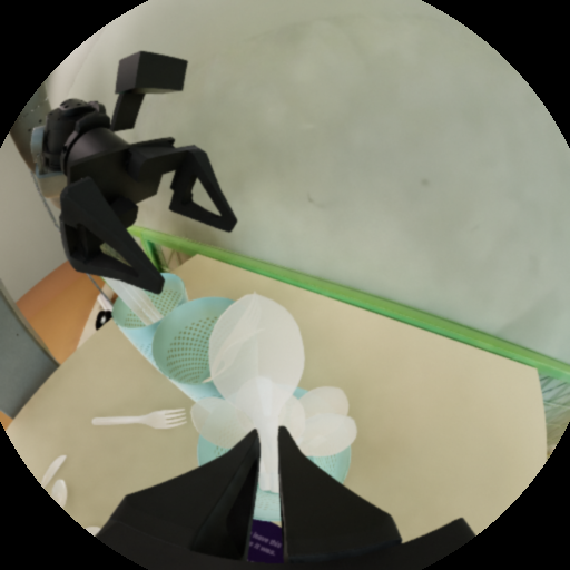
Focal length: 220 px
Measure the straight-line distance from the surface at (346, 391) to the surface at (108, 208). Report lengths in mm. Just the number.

281

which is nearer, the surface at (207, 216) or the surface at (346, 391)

surface at (207, 216)

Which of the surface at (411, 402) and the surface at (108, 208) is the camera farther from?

surface at (411, 402)

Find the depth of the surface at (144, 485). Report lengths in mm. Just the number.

125

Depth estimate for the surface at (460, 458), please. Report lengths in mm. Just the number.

137

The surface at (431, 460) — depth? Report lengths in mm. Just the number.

148

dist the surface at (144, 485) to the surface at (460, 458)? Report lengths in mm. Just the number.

360

